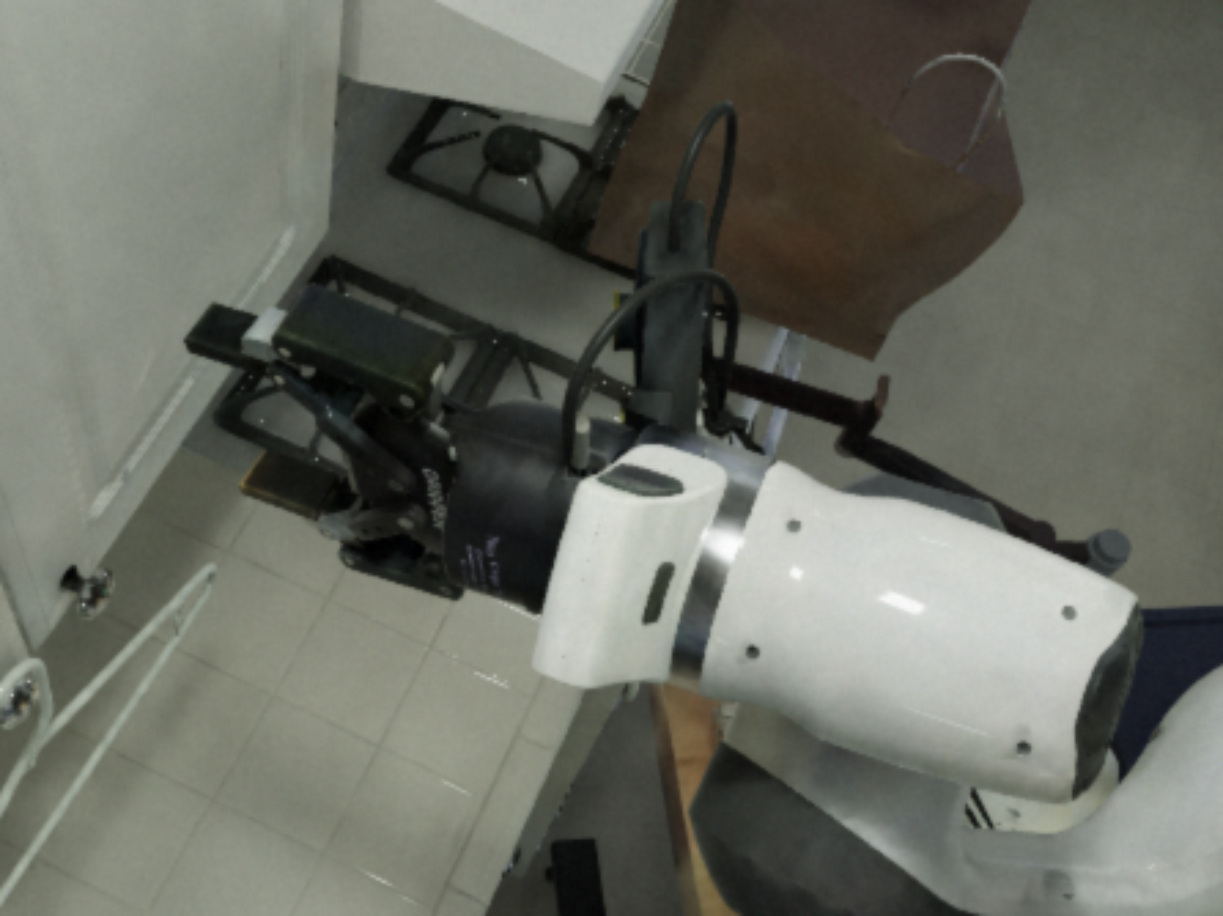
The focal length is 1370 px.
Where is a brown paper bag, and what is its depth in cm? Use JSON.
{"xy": [892, 196], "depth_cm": 133.8}
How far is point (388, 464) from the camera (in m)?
0.50
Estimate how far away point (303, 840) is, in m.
1.23
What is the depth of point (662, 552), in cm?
42.9
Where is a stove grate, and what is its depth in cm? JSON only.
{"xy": [464, 385], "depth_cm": 150.6}
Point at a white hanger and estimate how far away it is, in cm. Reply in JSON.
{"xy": [193, 582], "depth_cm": 99.9}
